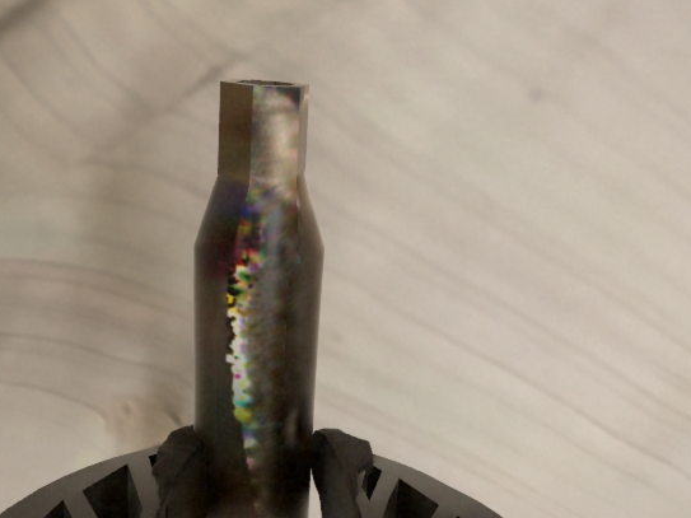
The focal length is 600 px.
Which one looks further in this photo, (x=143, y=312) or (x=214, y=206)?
(x=143, y=312)

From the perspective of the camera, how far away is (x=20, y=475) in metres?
0.186

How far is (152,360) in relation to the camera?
0.591 ft

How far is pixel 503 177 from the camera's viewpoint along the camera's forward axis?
17.6 cm

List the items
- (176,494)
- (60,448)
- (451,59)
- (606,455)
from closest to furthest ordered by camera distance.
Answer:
(176,494) → (451,59) → (60,448) → (606,455)

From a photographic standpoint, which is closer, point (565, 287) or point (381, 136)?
point (381, 136)

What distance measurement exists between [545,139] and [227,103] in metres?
0.119

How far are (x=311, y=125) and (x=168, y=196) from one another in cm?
4.5

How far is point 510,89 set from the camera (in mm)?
169

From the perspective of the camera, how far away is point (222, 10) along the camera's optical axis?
15.4cm

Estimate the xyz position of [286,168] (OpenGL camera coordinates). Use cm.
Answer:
(-0.8, 1.3, -8.3)

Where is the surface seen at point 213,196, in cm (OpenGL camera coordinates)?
(-2.0, 0.9, -8.6)

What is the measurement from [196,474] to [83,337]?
0.102m

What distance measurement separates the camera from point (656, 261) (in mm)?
190

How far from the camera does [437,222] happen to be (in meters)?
0.178

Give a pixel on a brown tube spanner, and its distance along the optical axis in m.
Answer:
(267,423), 0.092 m

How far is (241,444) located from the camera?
9.3 centimetres

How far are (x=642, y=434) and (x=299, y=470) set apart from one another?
6.08 inches
